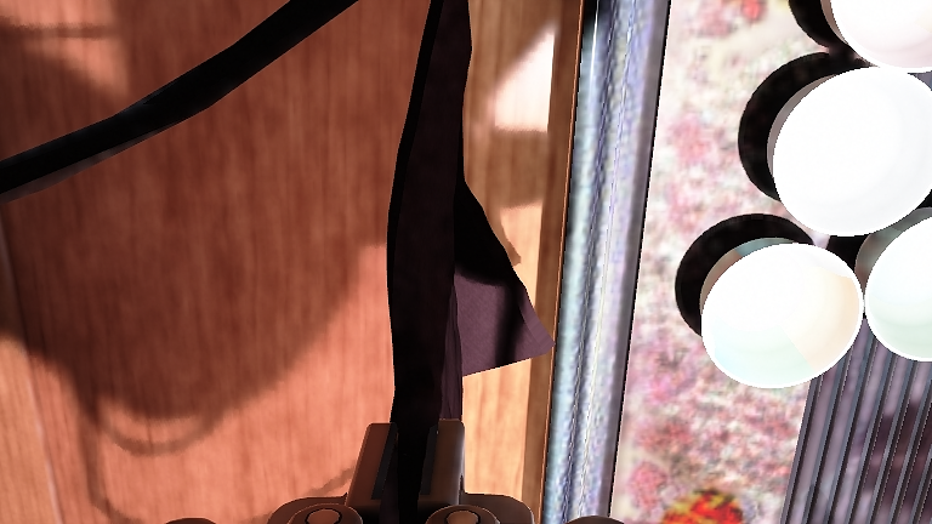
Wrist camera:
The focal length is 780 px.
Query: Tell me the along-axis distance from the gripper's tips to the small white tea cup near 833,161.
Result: 13.3 centimeters
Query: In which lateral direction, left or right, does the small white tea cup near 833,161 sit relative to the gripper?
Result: right
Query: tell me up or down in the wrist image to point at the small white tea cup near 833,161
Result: up
